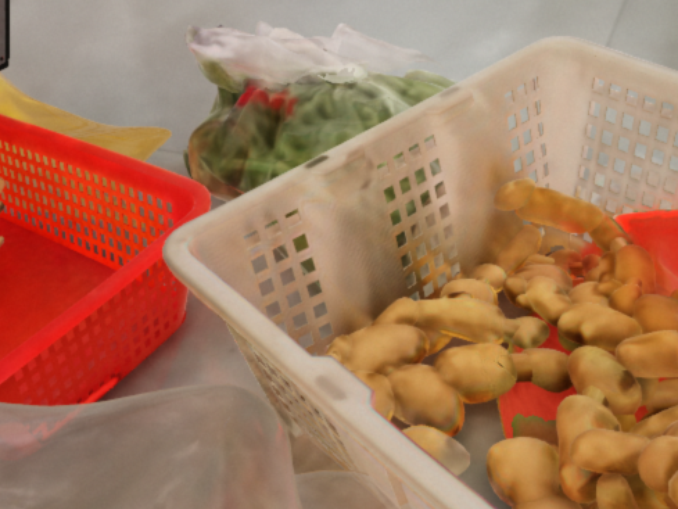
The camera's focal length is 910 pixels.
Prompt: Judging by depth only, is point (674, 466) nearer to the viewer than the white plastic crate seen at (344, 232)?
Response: yes

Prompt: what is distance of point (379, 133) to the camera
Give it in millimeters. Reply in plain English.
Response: Point (379, 133) sits 583 millimetres from the camera.

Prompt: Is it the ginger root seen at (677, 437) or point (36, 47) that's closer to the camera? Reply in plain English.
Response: Between the ginger root seen at (677, 437) and point (36, 47), the one closer to the camera is the ginger root seen at (677, 437).

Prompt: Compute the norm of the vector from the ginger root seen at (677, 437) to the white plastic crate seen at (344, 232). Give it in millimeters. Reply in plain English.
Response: Going straight from the ginger root seen at (677, 437) to the white plastic crate seen at (344, 232) covers 234 millimetres.

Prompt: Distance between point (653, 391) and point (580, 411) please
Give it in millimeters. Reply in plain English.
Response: Measured in 3D, the distance from point (653, 391) to point (580, 411) is 66 millimetres.

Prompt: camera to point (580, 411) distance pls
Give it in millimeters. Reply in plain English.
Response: The photo places point (580, 411) at a depth of 532 millimetres.

